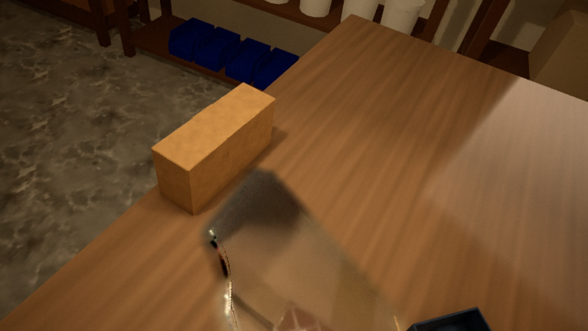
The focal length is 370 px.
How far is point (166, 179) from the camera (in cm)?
49.5
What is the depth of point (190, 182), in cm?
46.8
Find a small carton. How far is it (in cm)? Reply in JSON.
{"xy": [206, 149], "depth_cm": 47.7}
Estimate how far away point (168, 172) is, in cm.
48.0
